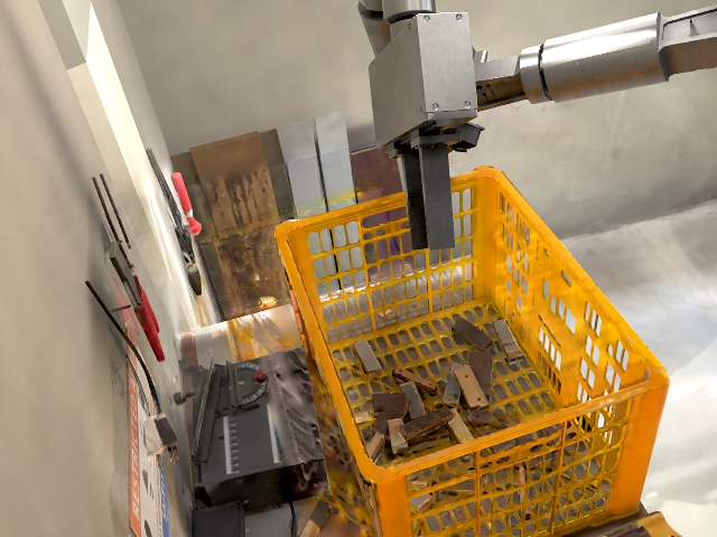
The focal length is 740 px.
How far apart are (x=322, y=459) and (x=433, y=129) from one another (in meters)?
0.429

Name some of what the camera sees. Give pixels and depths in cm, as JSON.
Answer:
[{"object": "yellow plastic basket", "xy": [639, 434], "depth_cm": 74.3}, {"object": "black box-shaped machine", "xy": [259, 452], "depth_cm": 86.6}, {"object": "flat rectangular block", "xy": [466, 386], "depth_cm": 97.7}]

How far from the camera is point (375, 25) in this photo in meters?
0.742

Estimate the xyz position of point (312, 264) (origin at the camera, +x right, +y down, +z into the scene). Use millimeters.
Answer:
(-62, -5, 981)

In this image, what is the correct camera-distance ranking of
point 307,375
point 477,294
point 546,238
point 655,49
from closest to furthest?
1. point 655,49
2. point 546,238
3. point 307,375
4. point 477,294

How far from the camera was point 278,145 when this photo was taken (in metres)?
1.772

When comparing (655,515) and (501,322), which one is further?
(501,322)

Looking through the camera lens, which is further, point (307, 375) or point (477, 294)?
point (477, 294)

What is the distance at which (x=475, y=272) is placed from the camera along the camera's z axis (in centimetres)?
108.4

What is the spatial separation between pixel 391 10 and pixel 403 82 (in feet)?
0.228

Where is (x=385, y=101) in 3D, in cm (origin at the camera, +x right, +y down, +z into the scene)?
(2.5, -15.5, 68.4)

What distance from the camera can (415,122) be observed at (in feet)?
1.986

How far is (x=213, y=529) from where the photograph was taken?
86.2 centimetres

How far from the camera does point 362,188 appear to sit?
1925 mm

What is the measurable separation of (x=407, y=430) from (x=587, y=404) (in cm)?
27.6

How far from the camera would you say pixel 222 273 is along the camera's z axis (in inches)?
75.26

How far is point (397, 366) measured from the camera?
104.3cm

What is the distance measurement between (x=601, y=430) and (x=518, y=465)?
0.187m
